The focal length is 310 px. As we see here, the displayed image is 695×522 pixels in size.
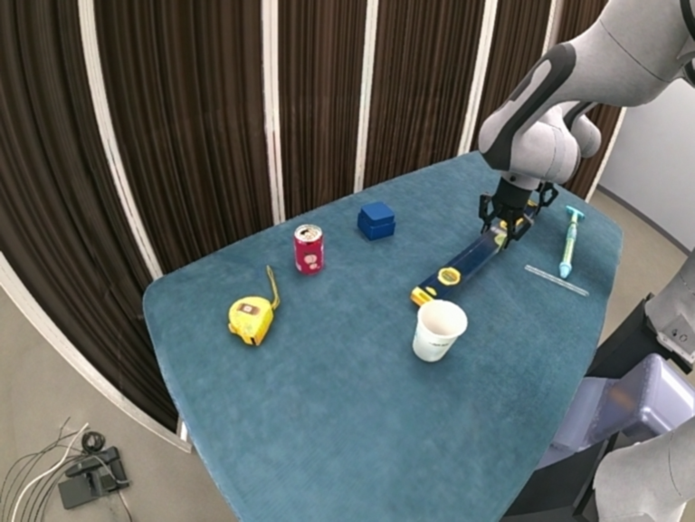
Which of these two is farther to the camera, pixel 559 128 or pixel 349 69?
pixel 349 69

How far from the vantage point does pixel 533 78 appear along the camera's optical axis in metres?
0.29

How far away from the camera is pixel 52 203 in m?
0.38

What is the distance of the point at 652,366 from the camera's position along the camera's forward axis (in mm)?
388

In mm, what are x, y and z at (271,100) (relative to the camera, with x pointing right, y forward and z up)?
(-223, 795, 473)

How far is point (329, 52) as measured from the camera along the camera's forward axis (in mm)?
871

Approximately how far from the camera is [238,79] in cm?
69.2

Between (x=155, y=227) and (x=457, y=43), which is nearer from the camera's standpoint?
(x=155, y=227)

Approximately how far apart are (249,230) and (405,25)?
1000 mm

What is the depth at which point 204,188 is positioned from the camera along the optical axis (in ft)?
2.69

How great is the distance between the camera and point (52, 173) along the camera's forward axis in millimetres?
373

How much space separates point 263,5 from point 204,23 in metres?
0.17

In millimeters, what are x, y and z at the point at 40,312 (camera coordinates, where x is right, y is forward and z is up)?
(-548, 341, -91)

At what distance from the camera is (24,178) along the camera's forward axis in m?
0.30

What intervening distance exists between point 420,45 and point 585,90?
1.01m

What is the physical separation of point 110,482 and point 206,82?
1.38 meters

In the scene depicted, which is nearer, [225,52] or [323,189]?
[225,52]
